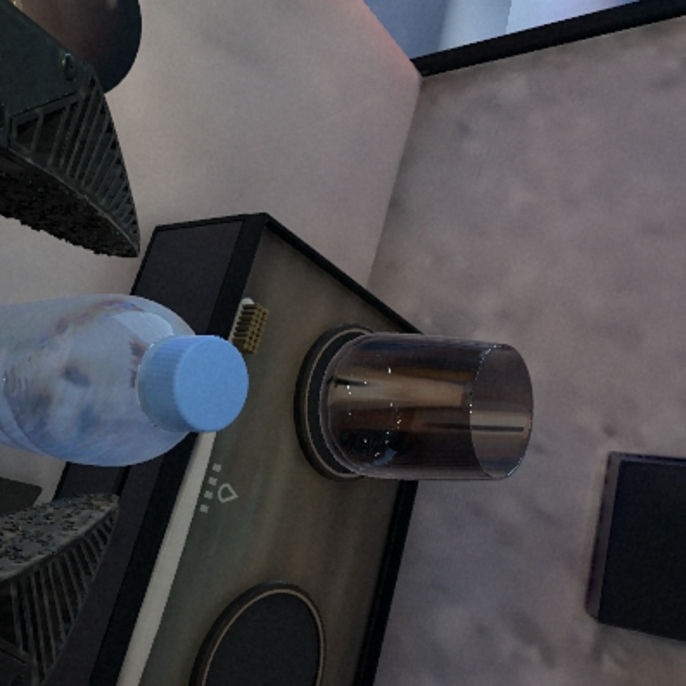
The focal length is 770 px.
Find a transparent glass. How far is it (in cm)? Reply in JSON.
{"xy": [413, 424], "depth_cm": 36.8}
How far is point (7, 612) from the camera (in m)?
0.134
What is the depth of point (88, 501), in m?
0.179
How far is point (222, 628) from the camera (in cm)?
35.1
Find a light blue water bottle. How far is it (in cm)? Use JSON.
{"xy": [28, 393], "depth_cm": 24.4}
